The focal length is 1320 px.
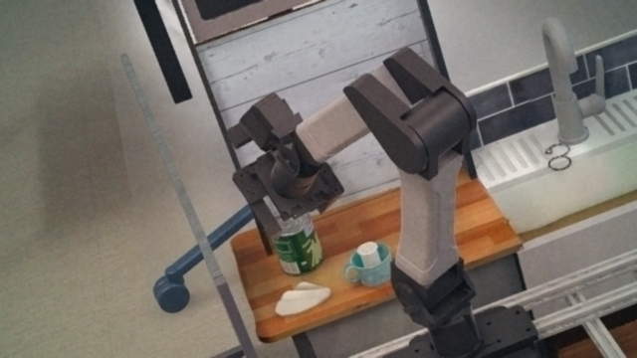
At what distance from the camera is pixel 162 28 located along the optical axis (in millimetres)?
3685

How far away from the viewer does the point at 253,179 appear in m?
1.835

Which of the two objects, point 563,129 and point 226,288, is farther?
point 563,129

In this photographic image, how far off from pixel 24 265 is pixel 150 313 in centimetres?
50.2

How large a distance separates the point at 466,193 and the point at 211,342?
95.6 cm

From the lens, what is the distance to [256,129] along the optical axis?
5.685 ft

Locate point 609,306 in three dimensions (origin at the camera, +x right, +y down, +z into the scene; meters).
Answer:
(0.380, 0.167, 1.730)

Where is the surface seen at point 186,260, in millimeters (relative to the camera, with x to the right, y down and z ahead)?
(-289, 178, 2906)

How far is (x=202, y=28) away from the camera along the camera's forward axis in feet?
6.197

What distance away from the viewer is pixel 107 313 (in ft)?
9.848

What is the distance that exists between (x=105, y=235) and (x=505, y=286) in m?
1.595

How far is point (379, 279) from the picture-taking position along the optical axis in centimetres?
187.5

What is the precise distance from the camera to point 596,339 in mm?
1699

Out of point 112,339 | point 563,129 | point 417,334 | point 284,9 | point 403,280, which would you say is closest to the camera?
point 403,280

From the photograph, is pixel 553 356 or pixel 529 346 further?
pixel 553 356

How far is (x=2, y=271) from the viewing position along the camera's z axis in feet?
10.811

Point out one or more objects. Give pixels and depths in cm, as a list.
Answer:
- white folded cloth (306,290): 190.7 cm
- tap lever (595,98): 202.7 cm
- can (300,248): 193.6 cm
- tap spout (561,71): 190.5 cm

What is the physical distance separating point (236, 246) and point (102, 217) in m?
1.366
